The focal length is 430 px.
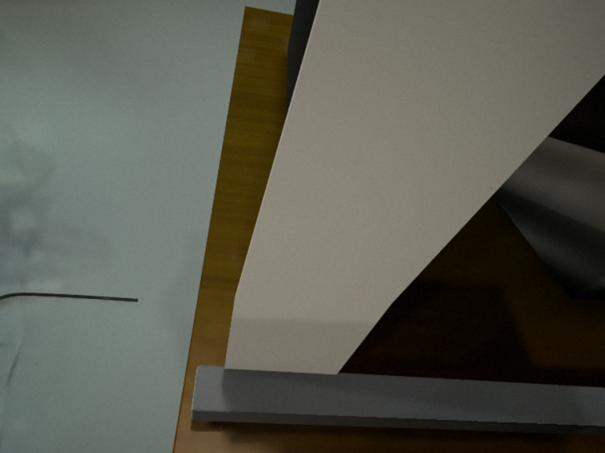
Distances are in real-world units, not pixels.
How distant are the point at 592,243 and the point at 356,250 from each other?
0.270m

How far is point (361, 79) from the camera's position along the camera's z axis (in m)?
0.092

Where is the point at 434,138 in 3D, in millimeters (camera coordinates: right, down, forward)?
(32, -21, 105)

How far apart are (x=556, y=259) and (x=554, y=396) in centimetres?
13.3

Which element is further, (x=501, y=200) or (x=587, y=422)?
(x=501, y=200)

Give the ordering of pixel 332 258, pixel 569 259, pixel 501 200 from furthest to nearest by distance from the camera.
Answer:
pixel 501 200
pixel 569 259
pixel 332 258

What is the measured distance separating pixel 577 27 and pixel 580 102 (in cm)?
28.1

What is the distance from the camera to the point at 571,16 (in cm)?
8.2

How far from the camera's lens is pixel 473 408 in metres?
0.249

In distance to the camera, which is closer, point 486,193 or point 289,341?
point 486,193

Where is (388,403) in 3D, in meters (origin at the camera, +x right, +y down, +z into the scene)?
(0.048, 0.098, 0.241)

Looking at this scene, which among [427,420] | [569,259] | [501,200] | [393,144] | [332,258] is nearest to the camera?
[393,144]

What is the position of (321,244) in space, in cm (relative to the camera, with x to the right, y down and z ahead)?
(0.6, 0.6, 14.1)

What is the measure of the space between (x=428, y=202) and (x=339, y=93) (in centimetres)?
4.7

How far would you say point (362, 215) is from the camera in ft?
0.424

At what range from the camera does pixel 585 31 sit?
0.084 metres

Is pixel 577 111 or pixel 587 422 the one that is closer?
pixel 587 422

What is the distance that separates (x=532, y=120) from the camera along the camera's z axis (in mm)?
101

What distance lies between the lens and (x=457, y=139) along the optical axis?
0.106 m

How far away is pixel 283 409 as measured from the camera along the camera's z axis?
0.229 metres

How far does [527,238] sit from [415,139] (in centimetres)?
32.3

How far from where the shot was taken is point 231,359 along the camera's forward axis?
22.4cm

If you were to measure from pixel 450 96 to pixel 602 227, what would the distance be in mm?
291
